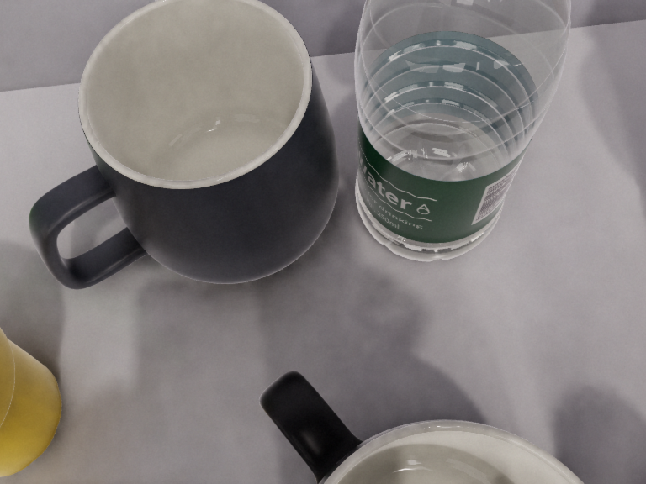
Compare the depth of the spot at <66, 128> and the dark grey mug seen at <244, 198>. Which is farther? the spot at <66, 128>
Need depth of the clear water bottle seen at <417, 132> from the camera. 7.5 inches
Where along the depth axis is the spot at <218, 379>, counting from the camera? 10.7 inches
Find the depth of the spot at <268, 88>. 11.4 inches
which one closer to camera, the spot at <110, 115> or the spot at <330, 48>? the spot at <110, 115>
Is the spot at <554, 363> nearer to the camera than the spot at <476, 452>, or the other way round? the spot at <476, 452>
Find the distance between the clear water bottle seen at <417, 132> and the dark grey mug seen at <244, 198>. 2.4 inches
how far is it the spot at <330, 48> to the spot at <66, 128> 5.3 inches
